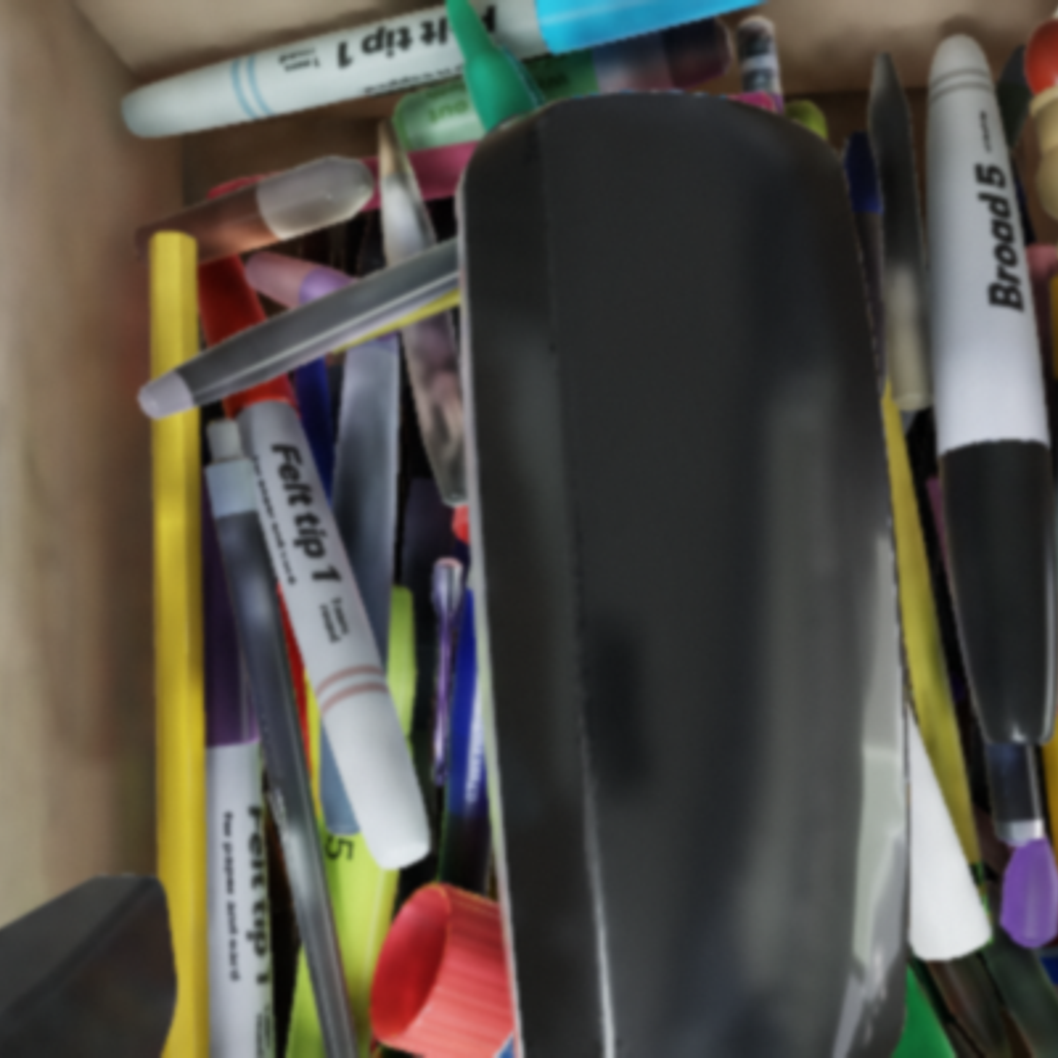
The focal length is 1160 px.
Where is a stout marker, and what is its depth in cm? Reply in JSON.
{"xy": [982, 353], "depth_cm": 20.4}
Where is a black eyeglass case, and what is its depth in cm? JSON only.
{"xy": [651, 564], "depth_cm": 16.4}
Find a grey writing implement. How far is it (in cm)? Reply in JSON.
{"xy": [228, 495], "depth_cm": 19.7}
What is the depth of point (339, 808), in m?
0.183
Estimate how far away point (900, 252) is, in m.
0.216
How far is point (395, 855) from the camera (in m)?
0.164
